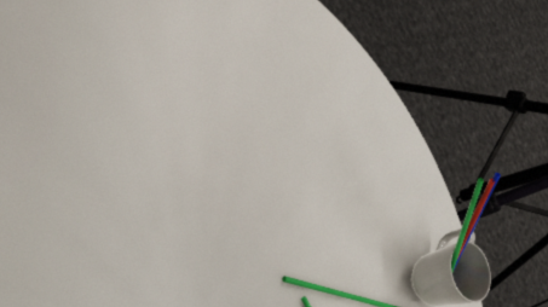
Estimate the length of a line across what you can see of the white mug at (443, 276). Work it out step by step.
True size ~ 11.8 cm
Edge pixels: (414, 291), (485, 257)
Size in the image = sqrt((485 - 414)**2 + (291 - 257)**2) = 79 px
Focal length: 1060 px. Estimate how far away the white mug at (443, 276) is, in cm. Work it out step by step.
Depth = focal length * true size / size in the image = 1060 * 11.8 / 79 = 158.3 cm
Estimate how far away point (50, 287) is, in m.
1.206
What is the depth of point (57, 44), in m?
1.280
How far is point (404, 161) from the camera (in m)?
1.659
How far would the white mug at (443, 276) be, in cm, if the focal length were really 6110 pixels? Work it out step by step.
Depth = focal length * true size / size in the image = 6110 * 11.8 / 79 = 912.6 cm
